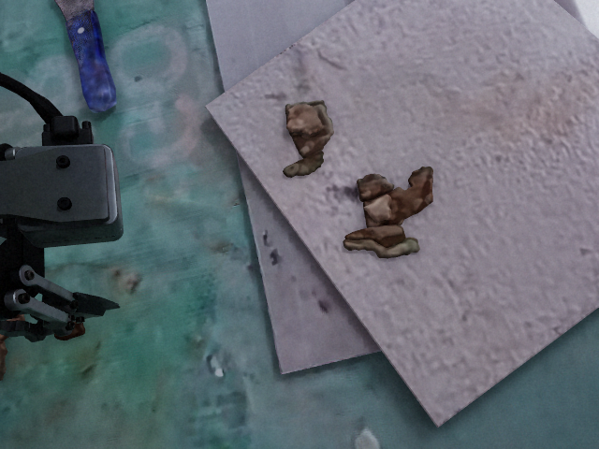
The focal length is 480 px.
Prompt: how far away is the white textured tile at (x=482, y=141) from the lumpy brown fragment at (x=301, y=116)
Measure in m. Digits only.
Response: 0.137

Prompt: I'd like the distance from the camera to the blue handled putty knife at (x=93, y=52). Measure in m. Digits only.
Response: 0.446

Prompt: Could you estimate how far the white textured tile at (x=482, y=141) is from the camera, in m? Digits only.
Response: 0.358

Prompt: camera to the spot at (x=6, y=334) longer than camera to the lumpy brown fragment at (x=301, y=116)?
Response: No.

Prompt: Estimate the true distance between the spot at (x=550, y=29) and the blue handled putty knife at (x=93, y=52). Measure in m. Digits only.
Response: 0.390

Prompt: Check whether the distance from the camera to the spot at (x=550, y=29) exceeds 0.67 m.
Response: No.

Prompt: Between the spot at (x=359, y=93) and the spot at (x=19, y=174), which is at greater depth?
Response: spot at (x=359, y=93)

